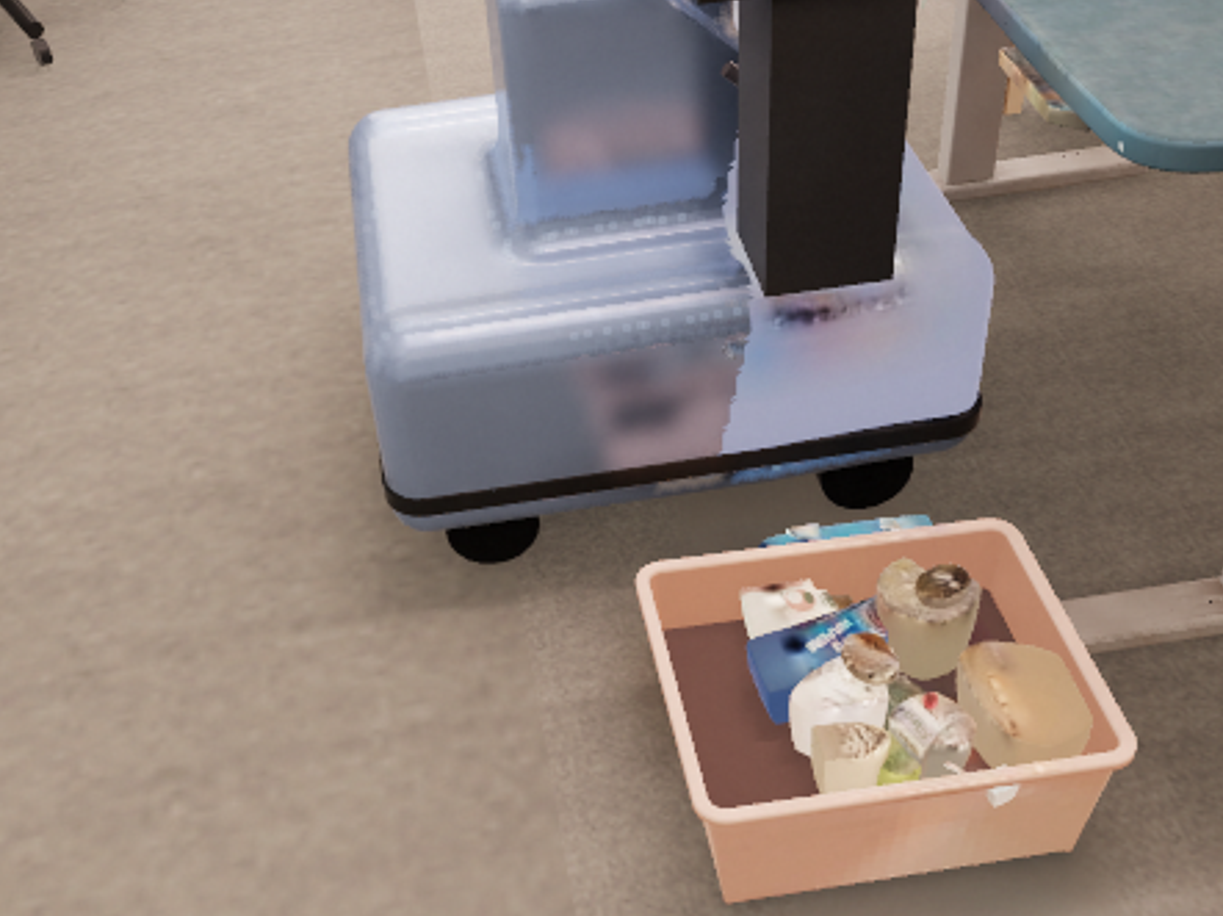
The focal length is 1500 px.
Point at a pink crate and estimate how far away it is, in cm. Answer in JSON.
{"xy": [972, 814], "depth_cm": 145.0}
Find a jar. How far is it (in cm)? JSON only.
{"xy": [933, 626], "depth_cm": 153.2}
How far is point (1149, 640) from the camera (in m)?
1.717
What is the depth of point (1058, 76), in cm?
123.6
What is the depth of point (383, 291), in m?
1.732
